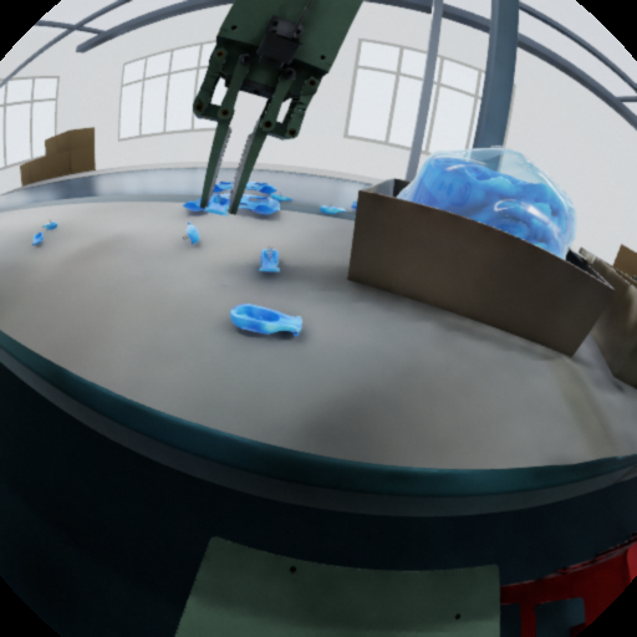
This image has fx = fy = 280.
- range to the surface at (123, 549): 46 cm
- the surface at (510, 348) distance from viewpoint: 19 cm
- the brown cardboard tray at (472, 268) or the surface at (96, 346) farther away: the brown cardboard tray at (472, 268)
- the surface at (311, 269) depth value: 25 cm
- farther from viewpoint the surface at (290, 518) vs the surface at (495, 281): the surface at (290, 518)
